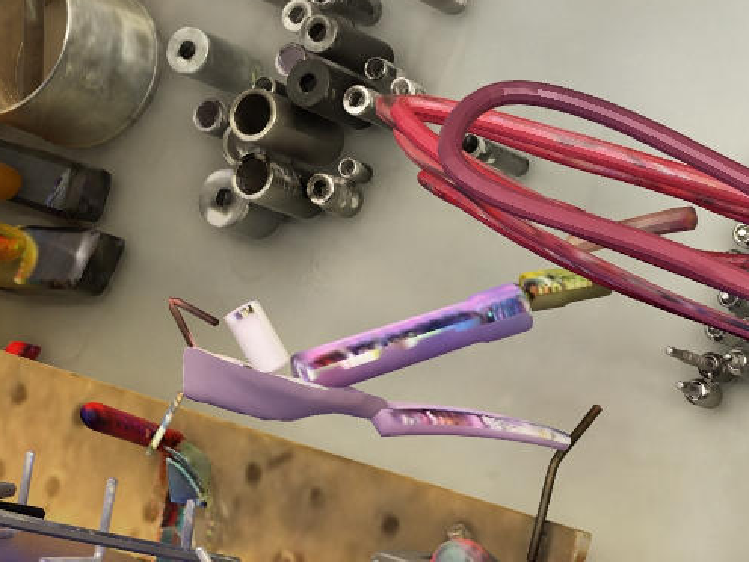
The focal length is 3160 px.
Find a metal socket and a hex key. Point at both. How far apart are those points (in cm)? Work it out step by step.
Metal socket: pixel (271, 185), depth ~ 173.1 cm
Hex key: pixel (535, 540), depth ~ 156.6 cm
Offset in the image plane ~ 22.6 cm
Depth offset = 173.1 - 156.6 = 16.5 cm
Total distance = sqrt(offset in the image plane**2 + depth offset**2) = sqrt(22.6**2 + 16.5**2) = 28.0 cm
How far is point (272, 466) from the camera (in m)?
1.643
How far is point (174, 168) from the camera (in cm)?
183.5
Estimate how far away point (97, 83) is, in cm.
180.7
